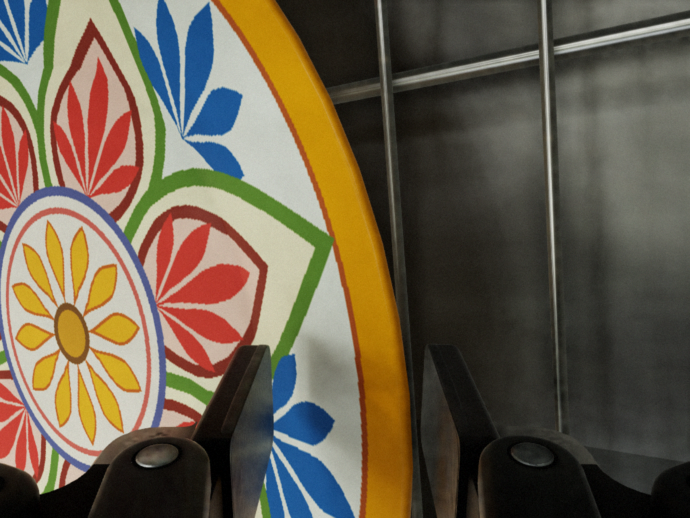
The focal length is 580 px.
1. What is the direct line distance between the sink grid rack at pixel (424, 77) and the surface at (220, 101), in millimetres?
45
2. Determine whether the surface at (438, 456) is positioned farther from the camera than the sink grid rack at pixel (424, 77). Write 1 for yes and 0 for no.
0
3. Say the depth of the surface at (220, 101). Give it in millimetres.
128
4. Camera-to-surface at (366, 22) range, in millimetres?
148
